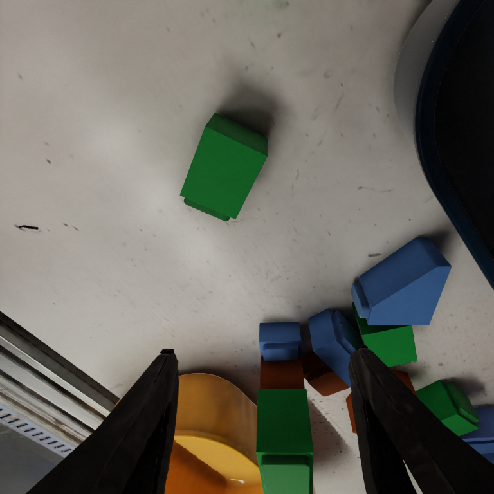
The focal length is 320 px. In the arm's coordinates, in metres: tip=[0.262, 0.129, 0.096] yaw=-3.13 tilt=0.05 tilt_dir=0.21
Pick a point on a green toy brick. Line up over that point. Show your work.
Green toy brick: at (278, 437)
Where the gripper would land: (266, 202)
Gap right in the picture ≈ 0.008 m
Gap up in the picture ≈ -0.105 m
Picture right, in the arm's axes = (cos(yaw), sin(yaw)) = (cos(-3.13), sin(-3.13)) = (-1.000, -0.012)
Picture up, in the arm's axes = (-sin(yaw), cos(yaw)) = (0.012, -1.000)
Move = gap right * picture right + gap up * picture up = 0.008 * (-1.000, -0.012) + (-0.105) * (0.012, -1.000) = (-0.009, 0.105) m
Goal = tip + move = (0.262, 0.129) + (-0.009, 0.105) = (0.253, 0.234) m
Distance to move = sqrt((-0.009)^2 + 0.105^2) = 0.105 m
Already lined up (within 0.02 m)? 0.105 >= 0.02, so no
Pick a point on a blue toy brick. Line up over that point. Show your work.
Blue toy brick: at (392, 282)
Where the gripper would land: (266, 202)
Gap right in the picture ≈ 0.079 m
Gap up in the picture ≈ -0.043 m
Picture right, in the arm's axes = (cos(yaw), sin(yaw)) = (cos(-3.13), sin(-3.13)) = (-1.000, -0.012)
Picture up, in the arm's axes = (-sin(yaw), cos(yaw)) = (0.012, -1.000)
Move = gap right * picture right + gap up * picture up = 0.079 * (-1.000, -0.012) + (-0.043) * (0.012, -1.000) = (-0.080, 0.042) m
Goal = tip + move = (0.262, 0.129) + (-0.080, 0.042) = (0.182, 0.171) m
Distance to move = sqrt((-0.080)^2 + 0.042^2) = 0.090 m
Already lined up (within 0.02 m)? 0.090 >= 0.02, so no
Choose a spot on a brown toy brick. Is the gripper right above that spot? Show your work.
Brown toy brick: at (279, 371)
Where the gripper would land: (266, 202)
Gap right in the picture ≈ 0.011 m
Gap up in the picture ≈ -0.121 m
Picture right, in the arm's axes = (cos(yaw), sin(yaw)) = (cos(-3.13), sin(-3.13)) = (-1.000, -0.012)
Picture up, in the arm's axes = (-sin(yaw), cos(yaw)) = (0.012, -1.000)
Move = gap right * picture right + gap up * picture up = 0.011 * (-1.000, -0.012) + (-0.121) * (0.012, -1.000) = (-0.012, 0.121) m
Goal = tip + move = (0.262, 0.129) + (-0.012, 0.121) = (0.250, 0.250) m
Distance to move = sqrt((-0.012)^2 + 0.121^2) = 0.122 m
Lined up (within 0.02 m)? 0.122 >= 0.02, so no
